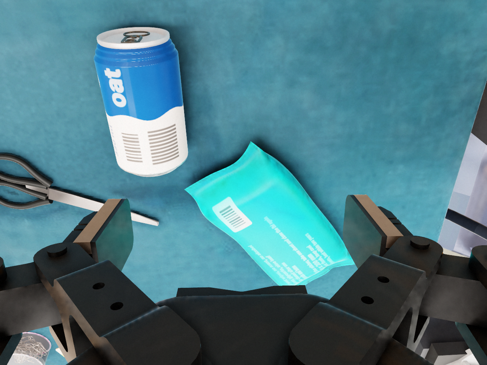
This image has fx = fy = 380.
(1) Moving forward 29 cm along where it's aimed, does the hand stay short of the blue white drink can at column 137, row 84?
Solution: No.
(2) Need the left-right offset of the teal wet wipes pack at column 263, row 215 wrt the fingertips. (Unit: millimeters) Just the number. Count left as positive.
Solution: -28
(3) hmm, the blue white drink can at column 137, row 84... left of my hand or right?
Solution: left
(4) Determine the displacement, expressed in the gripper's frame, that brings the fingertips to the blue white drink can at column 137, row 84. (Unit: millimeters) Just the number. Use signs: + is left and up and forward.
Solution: [73, 38, 147]
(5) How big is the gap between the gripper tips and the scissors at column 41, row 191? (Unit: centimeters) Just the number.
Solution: 32.4
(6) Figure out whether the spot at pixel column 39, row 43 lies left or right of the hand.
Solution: left
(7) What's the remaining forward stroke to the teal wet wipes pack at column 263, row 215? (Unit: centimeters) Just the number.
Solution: 20.9
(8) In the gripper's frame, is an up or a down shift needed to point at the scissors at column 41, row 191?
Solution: down
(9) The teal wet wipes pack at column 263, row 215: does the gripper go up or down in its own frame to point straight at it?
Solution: down
